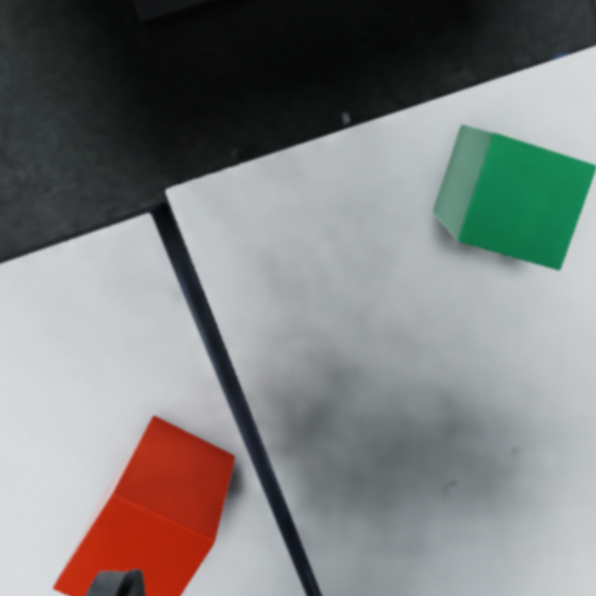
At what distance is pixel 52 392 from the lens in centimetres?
29.5

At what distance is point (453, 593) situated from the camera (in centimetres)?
34.1

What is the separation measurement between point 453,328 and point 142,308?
0.165 meters

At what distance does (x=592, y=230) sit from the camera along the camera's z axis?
0.786ft

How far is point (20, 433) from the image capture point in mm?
306

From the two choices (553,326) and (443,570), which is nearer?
(553,326)

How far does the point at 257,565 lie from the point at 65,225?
2.881 feet

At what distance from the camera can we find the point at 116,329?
27.8cm

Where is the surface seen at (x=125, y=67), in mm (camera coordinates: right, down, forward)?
(-331, -465, 884)

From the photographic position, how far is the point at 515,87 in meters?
0.208

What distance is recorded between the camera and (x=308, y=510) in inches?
12.61

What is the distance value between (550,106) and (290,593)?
30.9 centimetres

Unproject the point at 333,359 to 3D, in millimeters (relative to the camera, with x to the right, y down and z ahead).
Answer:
(25, 23, 280)

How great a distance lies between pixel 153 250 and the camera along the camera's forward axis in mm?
259

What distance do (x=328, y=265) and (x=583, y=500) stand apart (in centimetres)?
21.2

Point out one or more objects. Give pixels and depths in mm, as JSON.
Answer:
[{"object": "green cube", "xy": [485, 175], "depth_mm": 182}, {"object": "red cube", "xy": [180, 478], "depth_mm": 277}]
